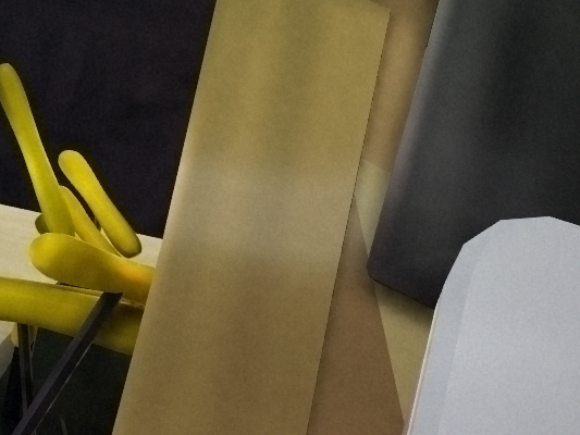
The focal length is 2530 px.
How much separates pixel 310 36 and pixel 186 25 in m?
1.61

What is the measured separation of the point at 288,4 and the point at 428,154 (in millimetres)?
105

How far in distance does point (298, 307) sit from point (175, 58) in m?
1.69

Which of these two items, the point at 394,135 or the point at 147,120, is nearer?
the point at 394,135

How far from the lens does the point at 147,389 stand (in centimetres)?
100.0

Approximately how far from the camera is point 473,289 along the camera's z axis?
0.68 meters

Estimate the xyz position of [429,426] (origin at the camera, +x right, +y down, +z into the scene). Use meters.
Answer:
(0.036, 0.054, 0.652)

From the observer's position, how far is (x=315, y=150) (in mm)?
1092

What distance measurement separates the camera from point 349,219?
42.27 inches

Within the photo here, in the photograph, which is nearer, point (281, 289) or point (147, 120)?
point (281, 289)

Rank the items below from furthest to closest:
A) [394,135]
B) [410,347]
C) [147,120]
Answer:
[147,120]
[394,135]
[410,347]

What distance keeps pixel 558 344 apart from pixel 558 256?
0.03 m

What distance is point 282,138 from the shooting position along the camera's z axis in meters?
1.09

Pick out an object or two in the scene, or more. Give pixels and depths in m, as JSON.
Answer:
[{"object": "yellow-handled utensil", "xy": [58, 250], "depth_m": 1.119}, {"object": "yellow rounded bar", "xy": [82, 177], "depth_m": 1.346}]

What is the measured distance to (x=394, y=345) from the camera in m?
1.04

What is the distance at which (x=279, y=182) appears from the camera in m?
1.08

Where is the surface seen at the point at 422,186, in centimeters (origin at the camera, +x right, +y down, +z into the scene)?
(5.6, -1.3, 107.9)

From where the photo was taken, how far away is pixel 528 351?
2.192 feet
